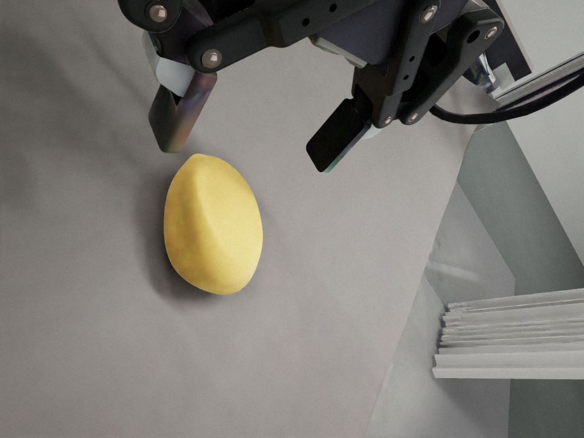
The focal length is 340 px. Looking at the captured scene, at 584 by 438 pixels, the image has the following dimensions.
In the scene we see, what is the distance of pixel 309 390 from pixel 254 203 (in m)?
0.137

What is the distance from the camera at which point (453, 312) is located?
1.808 meters

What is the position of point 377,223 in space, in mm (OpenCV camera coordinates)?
(90, 5, 358)

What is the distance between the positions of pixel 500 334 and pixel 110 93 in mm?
1800

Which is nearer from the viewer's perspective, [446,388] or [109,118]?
[109,118]

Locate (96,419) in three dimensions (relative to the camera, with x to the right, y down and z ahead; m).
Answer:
(-0.088, 0.090, 0.153)

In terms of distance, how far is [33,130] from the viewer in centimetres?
17.0

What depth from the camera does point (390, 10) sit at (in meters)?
0.118

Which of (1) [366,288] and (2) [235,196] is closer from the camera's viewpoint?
(2) [235,196]

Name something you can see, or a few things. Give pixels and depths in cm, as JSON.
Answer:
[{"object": "yellow lemon", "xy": [222, 243], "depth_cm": 17.3}]

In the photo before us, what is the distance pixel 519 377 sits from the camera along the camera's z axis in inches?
53.74

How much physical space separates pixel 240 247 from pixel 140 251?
0.056m

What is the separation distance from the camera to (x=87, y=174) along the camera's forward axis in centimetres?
18.1

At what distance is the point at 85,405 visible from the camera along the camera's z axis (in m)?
0.152

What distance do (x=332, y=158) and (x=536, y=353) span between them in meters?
1.624

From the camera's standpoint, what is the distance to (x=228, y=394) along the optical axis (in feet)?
0.647

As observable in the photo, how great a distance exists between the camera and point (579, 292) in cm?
148.4

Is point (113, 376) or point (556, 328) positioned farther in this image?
point (556, 328)
